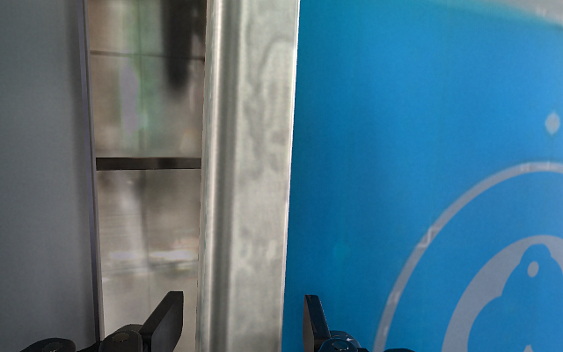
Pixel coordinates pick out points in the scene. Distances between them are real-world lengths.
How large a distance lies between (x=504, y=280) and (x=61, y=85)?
276mm

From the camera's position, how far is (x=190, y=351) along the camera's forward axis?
982mm

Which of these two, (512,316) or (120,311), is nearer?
(512,316)

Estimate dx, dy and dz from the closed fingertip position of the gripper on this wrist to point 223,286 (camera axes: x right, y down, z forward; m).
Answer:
(-0.005, -0.021, -0.029)

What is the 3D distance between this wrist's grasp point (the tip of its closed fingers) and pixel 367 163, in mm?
98

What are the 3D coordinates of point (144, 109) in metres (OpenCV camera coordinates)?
(-0.382, -0.186, 0.881)

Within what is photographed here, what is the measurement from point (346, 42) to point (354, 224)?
96mm

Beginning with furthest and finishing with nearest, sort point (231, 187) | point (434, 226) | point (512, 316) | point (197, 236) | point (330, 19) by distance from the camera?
point (197, 236)
point (512, 316)
point (434, 226)
point (330, 19)
point (231, 187)

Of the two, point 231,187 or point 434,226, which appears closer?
point 231,187

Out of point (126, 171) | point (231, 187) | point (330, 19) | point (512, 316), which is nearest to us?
point (231, 187)

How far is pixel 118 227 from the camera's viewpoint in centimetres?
88.5

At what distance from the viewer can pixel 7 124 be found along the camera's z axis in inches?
4.72

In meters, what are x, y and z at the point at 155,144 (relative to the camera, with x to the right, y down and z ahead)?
(-0.359, -0.089, 0.898)

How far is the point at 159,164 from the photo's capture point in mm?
824

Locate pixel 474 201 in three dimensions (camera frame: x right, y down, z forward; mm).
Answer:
(122, 16, 199)

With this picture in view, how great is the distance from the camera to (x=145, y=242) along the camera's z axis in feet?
2.991

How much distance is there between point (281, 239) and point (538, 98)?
0.205 m

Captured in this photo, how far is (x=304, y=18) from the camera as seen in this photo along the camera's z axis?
0.153 m

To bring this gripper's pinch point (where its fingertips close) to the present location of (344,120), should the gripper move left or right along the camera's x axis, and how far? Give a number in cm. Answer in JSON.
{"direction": "right", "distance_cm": 5.1}

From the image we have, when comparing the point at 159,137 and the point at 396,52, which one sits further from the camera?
the point at 159,137

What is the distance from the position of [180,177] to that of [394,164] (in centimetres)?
83.3

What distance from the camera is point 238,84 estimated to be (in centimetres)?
12.0

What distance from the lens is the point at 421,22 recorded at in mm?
175

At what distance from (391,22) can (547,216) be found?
0.587 ft

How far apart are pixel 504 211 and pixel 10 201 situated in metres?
0.268

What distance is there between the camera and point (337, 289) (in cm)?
17.2

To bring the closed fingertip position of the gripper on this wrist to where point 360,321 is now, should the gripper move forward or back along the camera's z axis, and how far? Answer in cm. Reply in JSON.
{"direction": "forward", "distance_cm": 2.5}
